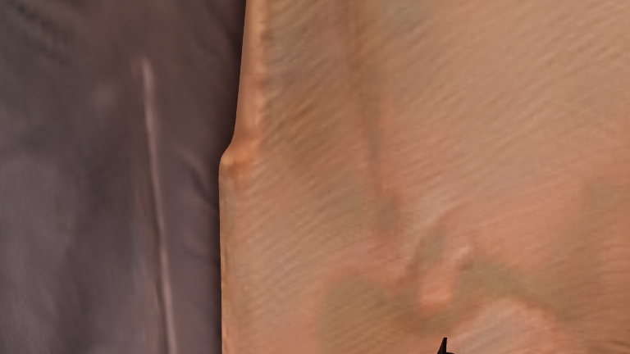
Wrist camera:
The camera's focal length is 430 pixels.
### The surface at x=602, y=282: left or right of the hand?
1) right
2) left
1

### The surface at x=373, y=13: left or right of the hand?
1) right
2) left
1

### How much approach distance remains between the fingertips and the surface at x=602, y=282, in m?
0.015 m

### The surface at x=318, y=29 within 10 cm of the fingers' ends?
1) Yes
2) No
1

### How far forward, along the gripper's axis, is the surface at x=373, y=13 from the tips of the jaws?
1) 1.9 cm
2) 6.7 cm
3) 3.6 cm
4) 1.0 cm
3

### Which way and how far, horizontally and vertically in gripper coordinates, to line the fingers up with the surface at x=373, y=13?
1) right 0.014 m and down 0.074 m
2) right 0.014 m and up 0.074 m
2

